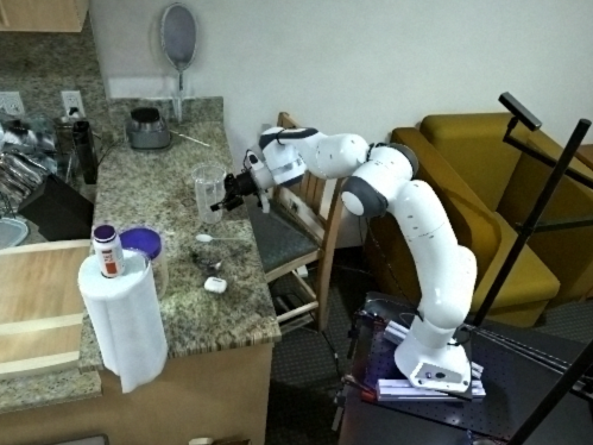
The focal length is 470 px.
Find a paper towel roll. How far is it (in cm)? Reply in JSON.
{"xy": [114, 315], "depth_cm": 94.8}
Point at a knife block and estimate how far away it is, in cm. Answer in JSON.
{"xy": [73, 223], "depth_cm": 149.4}
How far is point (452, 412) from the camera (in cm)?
133.4
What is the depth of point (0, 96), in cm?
175.8
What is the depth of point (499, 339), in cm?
155.6
